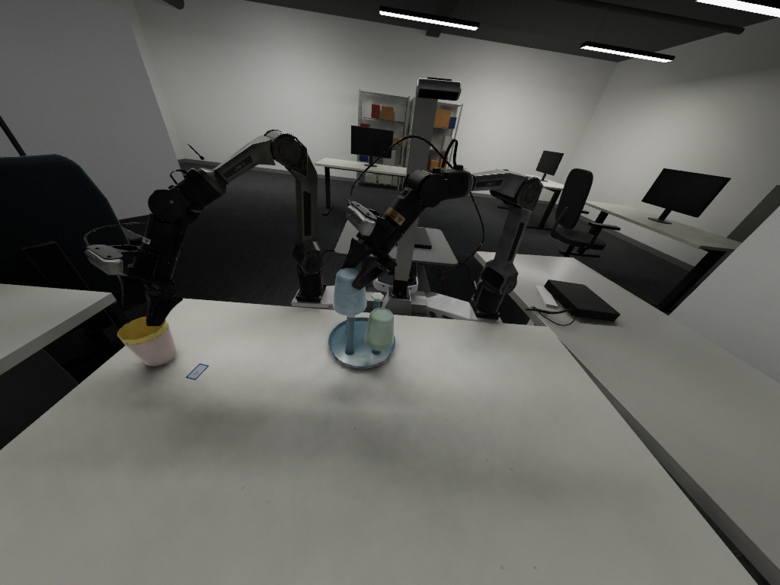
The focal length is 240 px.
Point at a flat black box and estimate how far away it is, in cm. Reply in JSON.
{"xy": [577, 301], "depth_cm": 90.1}
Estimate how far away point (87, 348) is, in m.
1.385
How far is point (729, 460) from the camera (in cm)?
50.5
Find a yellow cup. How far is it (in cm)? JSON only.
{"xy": [141, 333], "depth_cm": 52.6}
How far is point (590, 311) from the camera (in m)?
0.862
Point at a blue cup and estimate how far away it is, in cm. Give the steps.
Position in the image: (343, 303)
Opposite edges: (349, 268), (349, 316)
Apparent size = 316 - 268 = 48 px
Physical size ≈ 10.1 cm
Distance from the camera = focal length · physical size / apparent size = 240 · 10.1 / 48 = 50.5 cm
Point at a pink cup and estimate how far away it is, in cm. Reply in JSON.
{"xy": [164, 352], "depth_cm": 52.3}
